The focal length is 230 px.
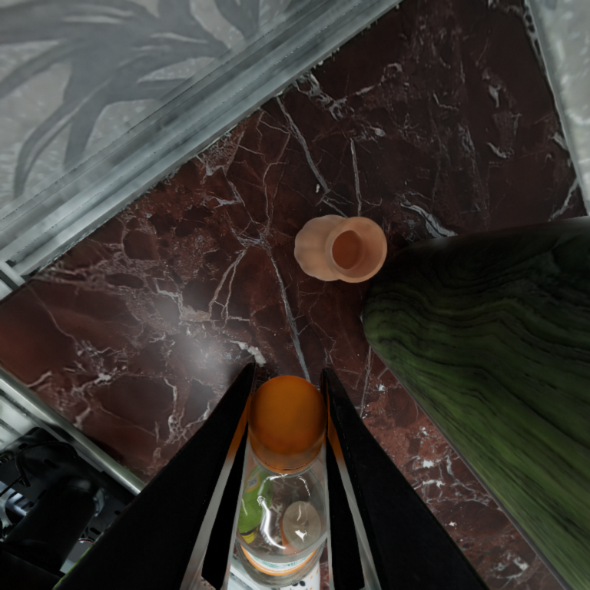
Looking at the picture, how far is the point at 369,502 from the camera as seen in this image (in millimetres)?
47

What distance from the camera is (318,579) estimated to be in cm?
33.2

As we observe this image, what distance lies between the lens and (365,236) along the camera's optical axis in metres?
0.162

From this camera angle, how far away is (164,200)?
241mm

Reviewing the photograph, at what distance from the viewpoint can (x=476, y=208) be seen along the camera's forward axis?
0.284m

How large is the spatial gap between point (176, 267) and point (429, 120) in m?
0.331

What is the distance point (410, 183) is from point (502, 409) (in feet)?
0.816

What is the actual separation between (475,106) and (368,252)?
254 mm

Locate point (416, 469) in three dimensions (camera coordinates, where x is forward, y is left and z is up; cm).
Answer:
(36.7, -19.7, -28.3)

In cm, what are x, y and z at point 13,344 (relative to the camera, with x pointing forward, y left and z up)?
(25.5, 31.7, -5.6)

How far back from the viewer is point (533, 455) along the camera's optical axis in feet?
0.303

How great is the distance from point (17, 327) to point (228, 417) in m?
0.342

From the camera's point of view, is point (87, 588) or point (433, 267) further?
point (433, 267)

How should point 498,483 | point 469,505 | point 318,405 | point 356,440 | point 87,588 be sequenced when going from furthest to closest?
1. point 469,505
2. point 498,483
3. point 318,405
4. point 356,440
5. point 87,588

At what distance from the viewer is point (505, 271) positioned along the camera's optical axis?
13.1 cm

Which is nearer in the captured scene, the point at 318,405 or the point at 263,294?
the point at 318,405

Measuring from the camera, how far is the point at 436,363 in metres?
0.152

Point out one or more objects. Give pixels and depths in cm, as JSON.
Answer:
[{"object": "orange brown container", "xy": [353, 250], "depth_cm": 22.4}]
